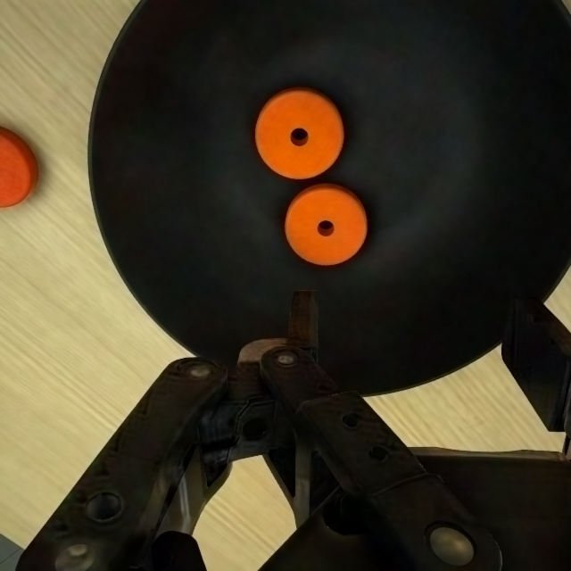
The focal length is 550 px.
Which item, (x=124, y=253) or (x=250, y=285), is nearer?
(x=124, y=253)

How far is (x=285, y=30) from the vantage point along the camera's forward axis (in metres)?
0.217

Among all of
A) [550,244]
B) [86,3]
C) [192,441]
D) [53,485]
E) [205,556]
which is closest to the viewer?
[192,441]

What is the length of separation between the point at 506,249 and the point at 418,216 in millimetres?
44

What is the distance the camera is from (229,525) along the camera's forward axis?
371 millimetres

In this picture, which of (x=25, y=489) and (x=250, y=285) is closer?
(x=250, y=285)

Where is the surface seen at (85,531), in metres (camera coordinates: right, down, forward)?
(-0.028, 0.035, 0.077)

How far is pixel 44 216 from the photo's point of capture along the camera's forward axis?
26.9cm

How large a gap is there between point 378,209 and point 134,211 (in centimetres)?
10.9

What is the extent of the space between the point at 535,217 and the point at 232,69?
13.4cm

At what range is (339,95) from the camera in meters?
0.230

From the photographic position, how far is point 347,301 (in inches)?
10.26

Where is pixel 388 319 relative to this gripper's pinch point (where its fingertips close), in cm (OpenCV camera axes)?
(0.9, 0.6, 8.1)

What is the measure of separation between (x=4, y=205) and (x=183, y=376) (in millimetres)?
189

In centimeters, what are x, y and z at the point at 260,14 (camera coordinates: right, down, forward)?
(-0.9, -10.3, 20.9)

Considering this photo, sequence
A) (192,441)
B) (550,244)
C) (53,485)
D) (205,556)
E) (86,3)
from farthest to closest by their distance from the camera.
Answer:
(205,556)
(53,485)
(86,3)
(550,244)
(192,441)

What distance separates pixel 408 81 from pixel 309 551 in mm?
198

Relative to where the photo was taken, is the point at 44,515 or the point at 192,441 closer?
the point at 192,441

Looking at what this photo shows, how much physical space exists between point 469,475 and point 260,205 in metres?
0.183

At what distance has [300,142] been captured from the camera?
0.771 feet

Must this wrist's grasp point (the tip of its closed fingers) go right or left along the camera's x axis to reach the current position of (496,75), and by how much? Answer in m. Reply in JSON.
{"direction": "right", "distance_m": 0.042}

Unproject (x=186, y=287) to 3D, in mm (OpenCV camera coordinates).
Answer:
(-43, 1, 235)

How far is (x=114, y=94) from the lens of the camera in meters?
0.182

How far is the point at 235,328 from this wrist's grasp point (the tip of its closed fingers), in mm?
94

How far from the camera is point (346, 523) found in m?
0.086

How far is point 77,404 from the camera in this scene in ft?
1.073

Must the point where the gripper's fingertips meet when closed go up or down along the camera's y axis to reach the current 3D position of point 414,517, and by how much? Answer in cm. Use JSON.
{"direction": "down", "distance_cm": 2.2}
